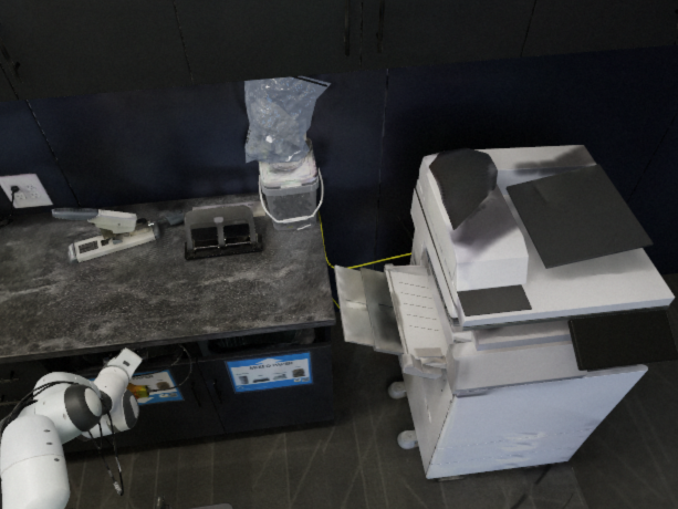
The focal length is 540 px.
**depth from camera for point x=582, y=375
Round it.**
Maybe 1.6 m.

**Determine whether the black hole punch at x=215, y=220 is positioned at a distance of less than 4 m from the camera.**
Yep

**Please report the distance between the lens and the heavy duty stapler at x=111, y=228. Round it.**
Looks like 1.8 m.

